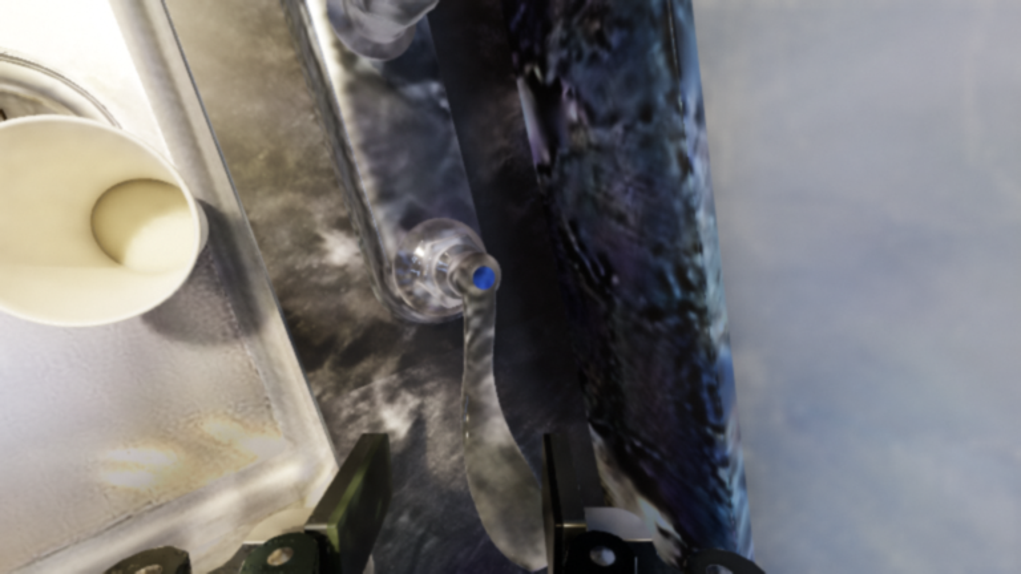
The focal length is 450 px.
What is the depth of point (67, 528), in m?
0.279
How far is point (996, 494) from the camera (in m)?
0.122
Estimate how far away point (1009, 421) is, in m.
0.115
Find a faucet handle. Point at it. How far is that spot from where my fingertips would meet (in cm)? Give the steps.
Where the fingertips would meet: at (466, 459), depth ~ 12.5 cm
Faucet handle: at (495, 500), depth ~ 15.0 cm
Forward = object depth - fingertip depth = 15.0 - 12.5 = 2.5 cm
Right of the fingertips ~ 0.7 cm
Down from the fingertips ~ 2.3 cm
Straight-line distance = sqrt(forward**2 + right**2 + down**2) = sqrt(2.5**2 + 0.7**2 + 2.3**2) = 3.5 cm
